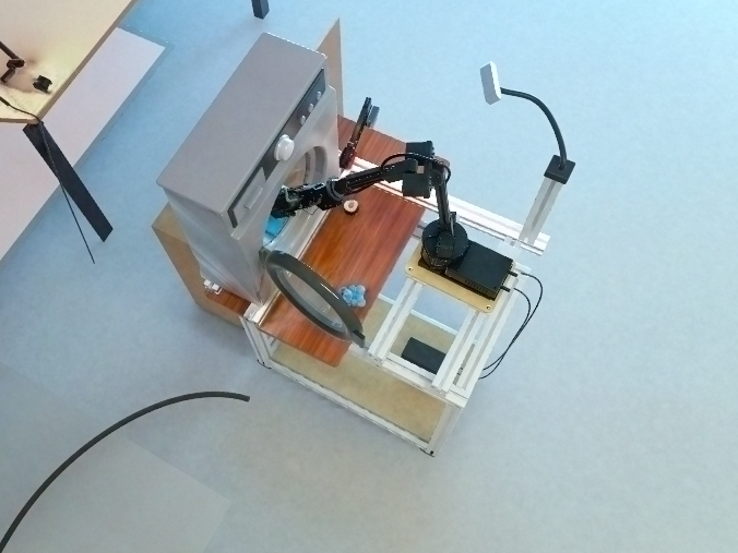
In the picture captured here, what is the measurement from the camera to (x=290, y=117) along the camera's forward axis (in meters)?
1.33

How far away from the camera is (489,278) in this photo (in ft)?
5.21

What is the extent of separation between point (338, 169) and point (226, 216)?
1.672 ft

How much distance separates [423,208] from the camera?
178.1 cm

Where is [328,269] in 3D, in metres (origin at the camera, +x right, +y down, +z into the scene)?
(-0.098, -0.016, 1.714)

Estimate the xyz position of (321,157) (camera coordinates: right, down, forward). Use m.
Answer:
(-0.105, -0.264, 1.589)

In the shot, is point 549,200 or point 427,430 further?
point 427,430

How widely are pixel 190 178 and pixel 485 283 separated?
26.89 inches

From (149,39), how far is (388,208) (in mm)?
1710

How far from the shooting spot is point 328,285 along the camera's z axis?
4.376 feet

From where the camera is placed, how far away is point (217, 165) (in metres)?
1.26

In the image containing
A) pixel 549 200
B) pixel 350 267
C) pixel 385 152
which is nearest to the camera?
pixel 549 200

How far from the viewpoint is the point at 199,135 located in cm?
128.7

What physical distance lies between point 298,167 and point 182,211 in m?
0.38

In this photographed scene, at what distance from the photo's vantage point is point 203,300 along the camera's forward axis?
236.3 centimetres

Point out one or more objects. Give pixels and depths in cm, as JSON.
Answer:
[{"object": "grey washing machine soap drawer", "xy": [252, 194], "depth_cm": 129.7}, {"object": "grey washing machine door", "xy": [318, 307], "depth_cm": 149.3}]

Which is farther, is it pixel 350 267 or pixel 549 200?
pixel 350 267

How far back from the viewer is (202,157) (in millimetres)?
1269
